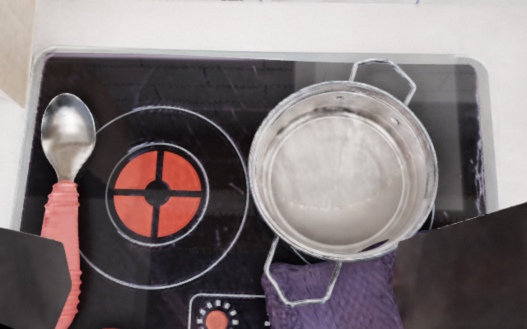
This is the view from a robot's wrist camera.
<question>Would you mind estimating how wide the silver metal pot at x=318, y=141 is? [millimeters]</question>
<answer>Looks like 99 millimeters.</answer>
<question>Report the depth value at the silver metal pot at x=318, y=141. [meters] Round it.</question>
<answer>Close to 0.34 meters.</answer>
